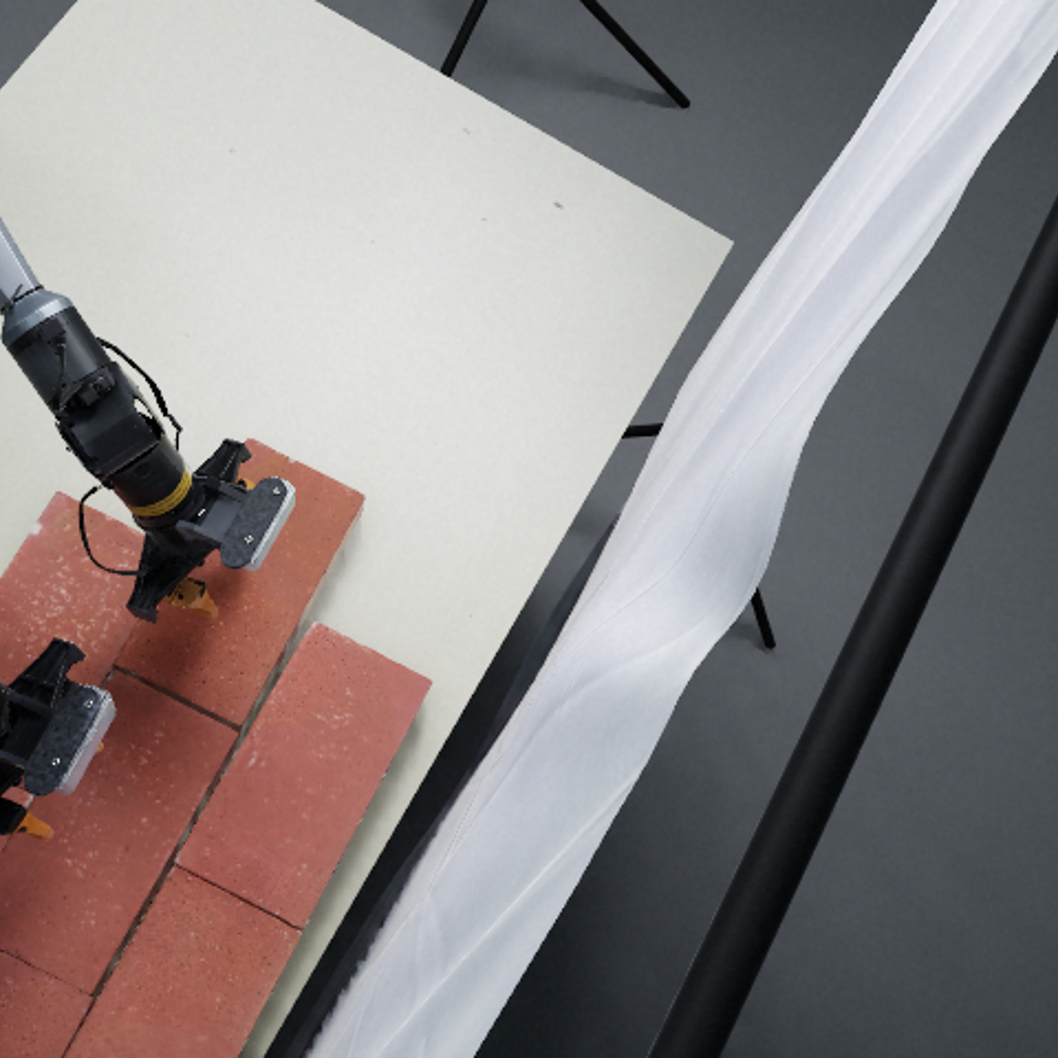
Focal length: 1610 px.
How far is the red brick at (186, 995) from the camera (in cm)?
127.5
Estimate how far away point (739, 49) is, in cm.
271.2
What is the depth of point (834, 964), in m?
2.200
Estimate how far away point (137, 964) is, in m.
1.277
